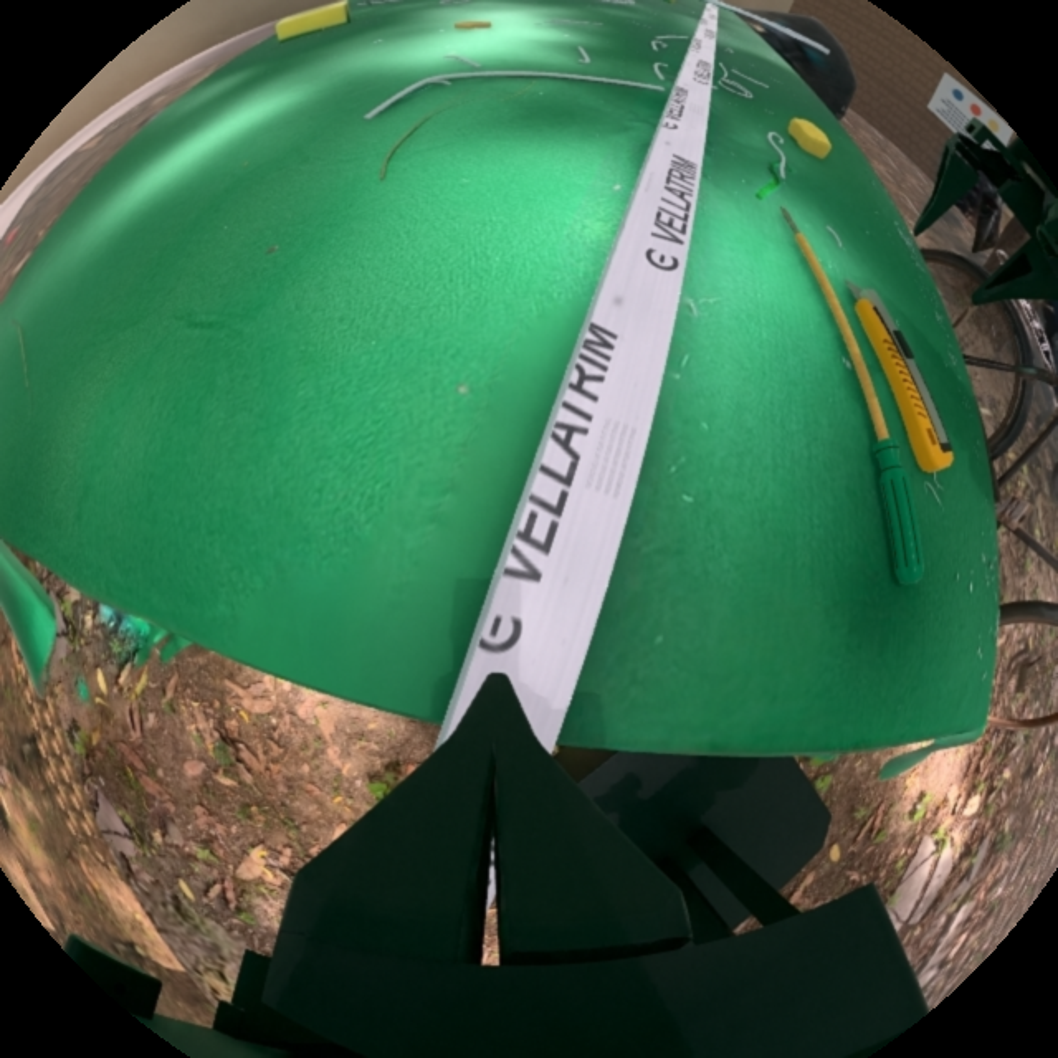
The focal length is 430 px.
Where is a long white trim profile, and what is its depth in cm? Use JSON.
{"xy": [595, 435], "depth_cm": 16.1}
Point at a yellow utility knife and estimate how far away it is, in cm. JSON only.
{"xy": [939, 452], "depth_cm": 19.4}
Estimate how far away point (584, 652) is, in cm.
14.5
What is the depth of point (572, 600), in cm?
14.8
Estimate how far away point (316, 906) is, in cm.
2.8
